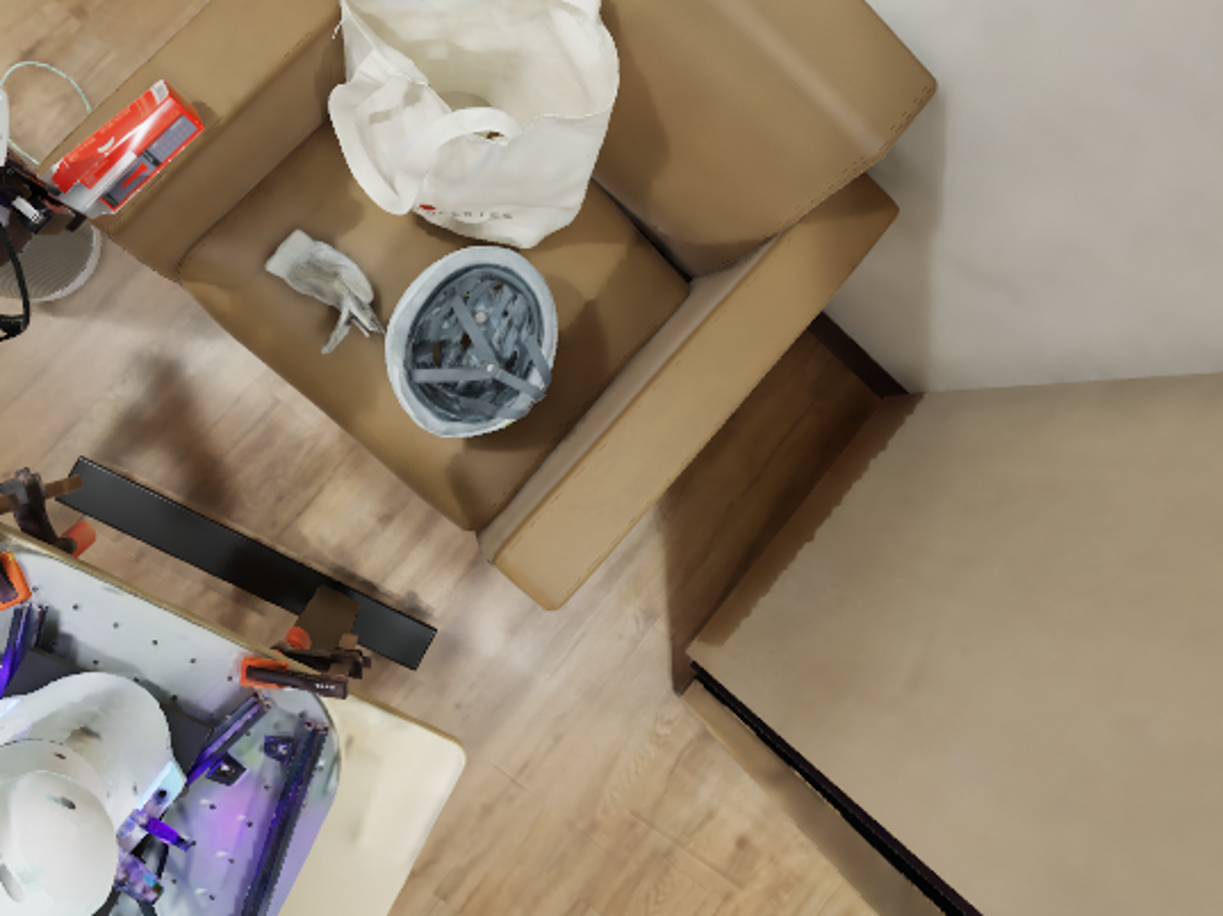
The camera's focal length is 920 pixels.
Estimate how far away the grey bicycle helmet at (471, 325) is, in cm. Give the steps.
Real span: about 23.8 cm
Edges: (471, 248), (471, 435)
Apparent span = 435 - 248 = 187 px
Distance = focal length * real span / apparent span = 920 * 23.8 / 187 = 117.1 cm
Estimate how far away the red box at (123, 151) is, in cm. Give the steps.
Real span: about 13.2 cm
Edges: (86, 186), (183, 98)
Apparent span = sqrt((183 - 86)^2 + (186 - 98)^2) = 131 px
Distance = focal length * real span / apparent span = 920 * 13.2 / 131 = 92.7 cm
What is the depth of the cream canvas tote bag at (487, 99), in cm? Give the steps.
Real span: about 32.0 cm
Edges: (332, 90), (612, 107)
Apparent span = sqrt((612 - 332)^2 + (107 - 90)^2) = 281 px
Distance = focal length * real span / apparent span = 920 * 32.0 / 281 = 104.8 cm
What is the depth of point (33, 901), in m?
0.521
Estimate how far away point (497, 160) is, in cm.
102.6
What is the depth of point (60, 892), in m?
0.530
